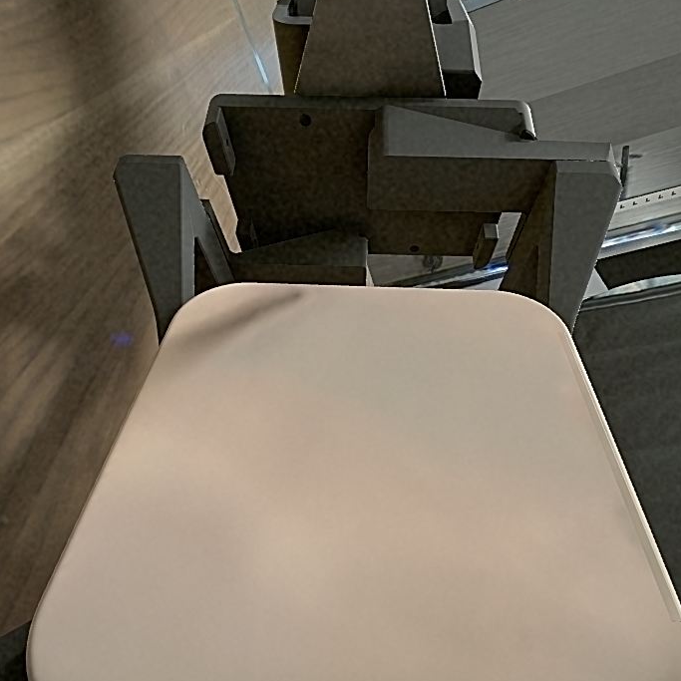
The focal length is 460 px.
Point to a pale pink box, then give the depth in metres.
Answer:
[389, 591], 0.066 metres

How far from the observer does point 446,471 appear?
0.265 feet

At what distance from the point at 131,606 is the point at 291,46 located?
19.0 centimetres

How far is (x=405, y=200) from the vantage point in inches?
5.85

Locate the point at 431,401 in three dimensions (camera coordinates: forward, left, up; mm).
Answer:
(93, -19, -13)

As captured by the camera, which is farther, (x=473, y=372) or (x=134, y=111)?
(x=134, y=111)

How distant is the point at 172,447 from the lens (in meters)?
0.087

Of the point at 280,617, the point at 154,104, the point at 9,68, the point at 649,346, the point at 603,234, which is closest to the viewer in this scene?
the point at 280,617

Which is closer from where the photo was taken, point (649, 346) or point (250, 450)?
point (250, 450)

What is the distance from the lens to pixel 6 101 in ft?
0.653

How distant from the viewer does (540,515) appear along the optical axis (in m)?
0.074

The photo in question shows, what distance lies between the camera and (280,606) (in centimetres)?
6.5

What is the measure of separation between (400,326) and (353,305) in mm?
14

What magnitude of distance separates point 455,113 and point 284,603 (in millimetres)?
140

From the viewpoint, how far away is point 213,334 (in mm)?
110

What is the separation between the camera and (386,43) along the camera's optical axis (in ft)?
0.450

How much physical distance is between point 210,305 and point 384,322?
4.3cm

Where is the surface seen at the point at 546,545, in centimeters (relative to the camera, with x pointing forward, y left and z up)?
(7.0, -3.4, -3.3)
